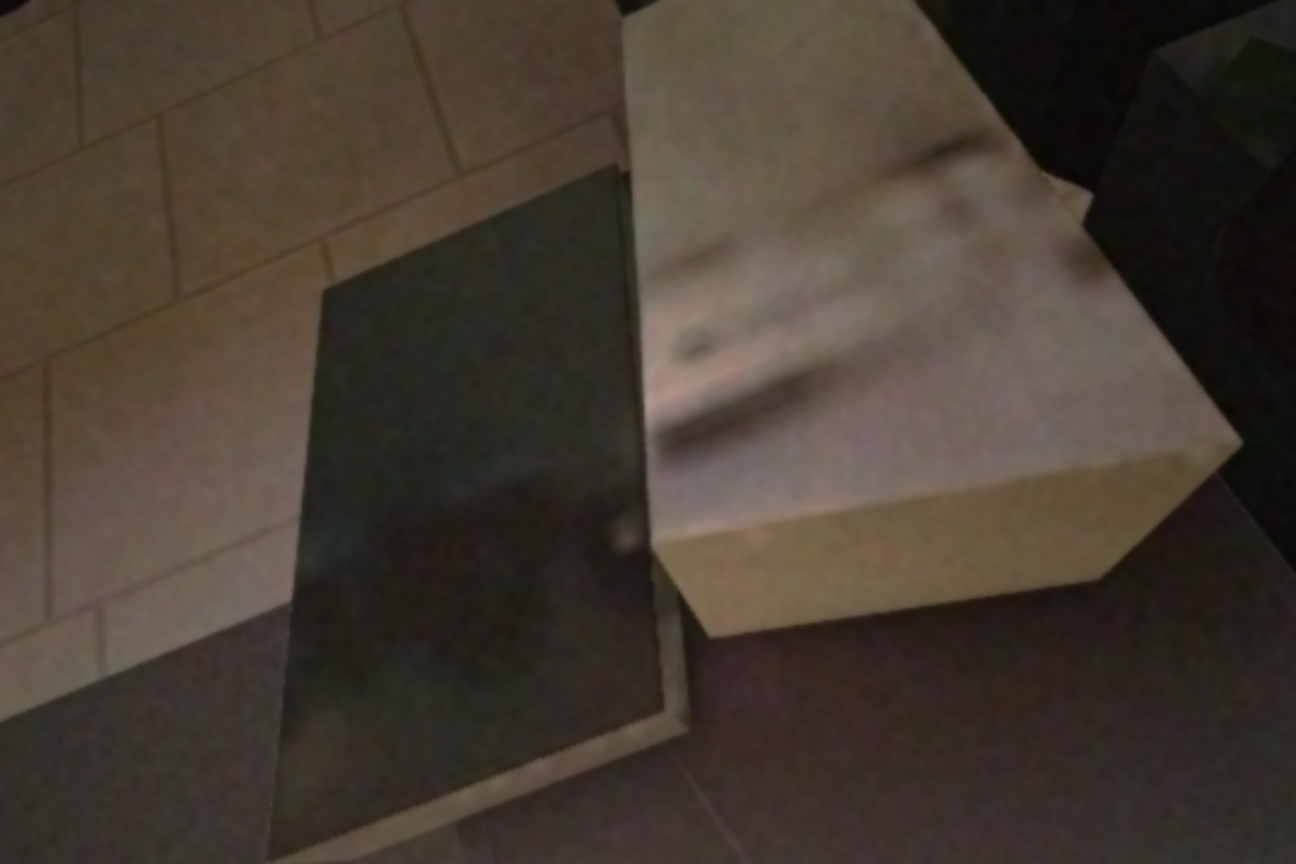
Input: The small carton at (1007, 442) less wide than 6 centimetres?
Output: No
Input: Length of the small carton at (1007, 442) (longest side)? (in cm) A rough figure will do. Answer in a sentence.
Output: My estimate is 13 centimetres.
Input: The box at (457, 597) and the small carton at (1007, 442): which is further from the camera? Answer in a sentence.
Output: The box is more distant.
